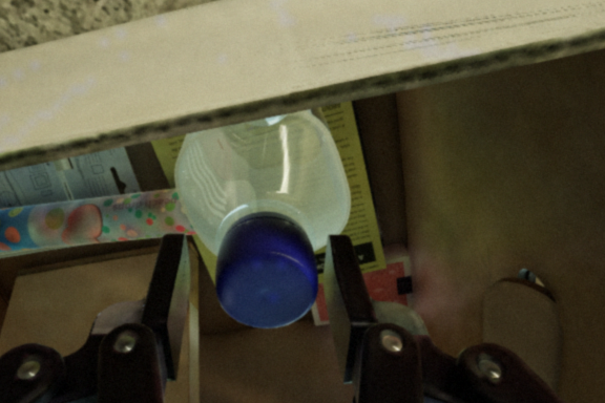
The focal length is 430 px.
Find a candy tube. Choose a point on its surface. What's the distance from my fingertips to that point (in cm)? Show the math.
Where the fingertips would meet: pixel (256, 252), depth ≈ 14.0 cm
Candy tube: pixel (4, 228), depth ≈ 31.3 cm
Forward = object depth − fingertip depth = 31.3 − 14.0 = 17.3 cm
Right of the fingertips ≈ -18.2 cm
Down from the fingertips ≈ 1.8 cm
Distance = √(forward² + right² + down²) = √(17.3² + (-18.2)² + 1.8²) = 25.2 cm
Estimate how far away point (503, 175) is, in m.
0.16
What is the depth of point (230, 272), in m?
0.12
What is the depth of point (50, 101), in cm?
9.3
